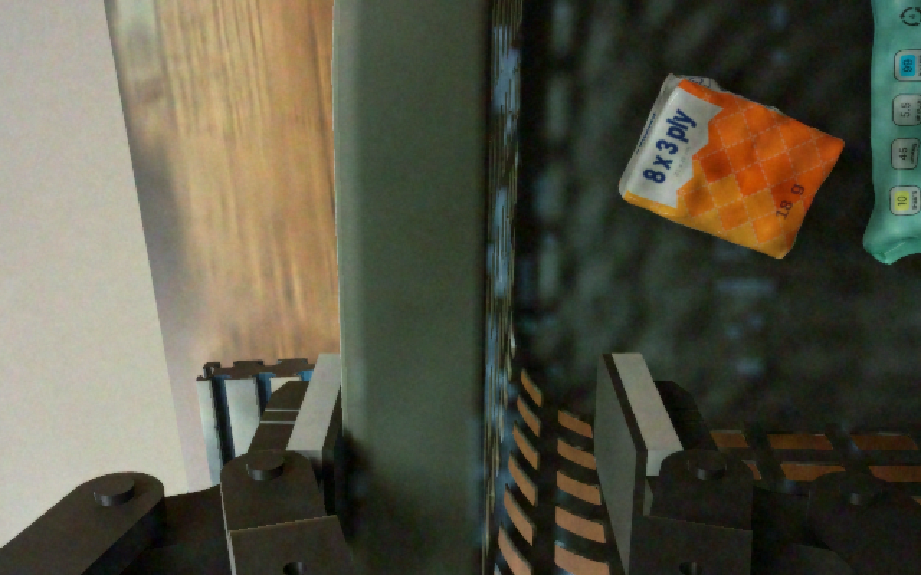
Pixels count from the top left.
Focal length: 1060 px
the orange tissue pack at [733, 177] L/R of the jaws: right
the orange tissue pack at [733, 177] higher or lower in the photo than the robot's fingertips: higher
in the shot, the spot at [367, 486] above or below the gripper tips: below
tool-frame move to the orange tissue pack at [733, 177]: right by 0.104 m, down by 0.020 m and forward by 0.242 m
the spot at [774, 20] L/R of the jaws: right
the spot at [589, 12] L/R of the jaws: right
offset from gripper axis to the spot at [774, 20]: right by 0.121 m and up by 0.037 m
